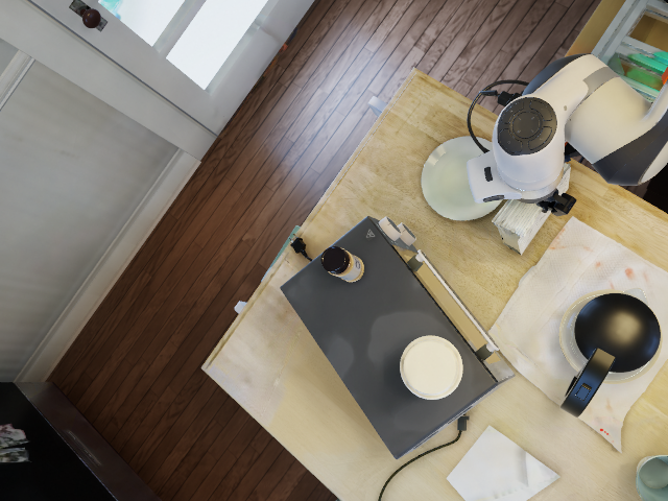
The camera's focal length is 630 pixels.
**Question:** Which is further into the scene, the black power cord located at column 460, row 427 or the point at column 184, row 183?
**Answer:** point at column 184, row 183

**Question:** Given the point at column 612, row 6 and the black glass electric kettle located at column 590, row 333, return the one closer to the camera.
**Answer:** black glass electric kettle located at column 590, row 333

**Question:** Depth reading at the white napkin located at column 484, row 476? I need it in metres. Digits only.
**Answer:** 1.13

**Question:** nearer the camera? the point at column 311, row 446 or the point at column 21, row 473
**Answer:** point at column 311, row 446

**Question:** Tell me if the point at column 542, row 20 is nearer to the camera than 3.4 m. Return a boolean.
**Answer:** true

